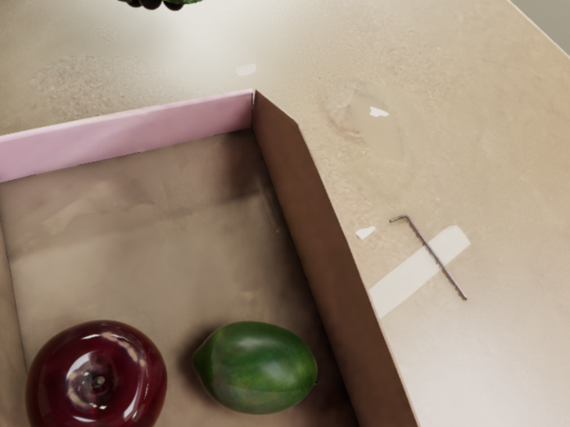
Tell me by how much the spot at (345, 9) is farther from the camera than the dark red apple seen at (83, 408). 243 mm
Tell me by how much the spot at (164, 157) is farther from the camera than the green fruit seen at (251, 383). 118 mm
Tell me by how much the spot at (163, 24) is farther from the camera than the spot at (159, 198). 75 mm
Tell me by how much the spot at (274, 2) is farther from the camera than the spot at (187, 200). 98 mm
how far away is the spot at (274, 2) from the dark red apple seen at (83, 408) 405 mm
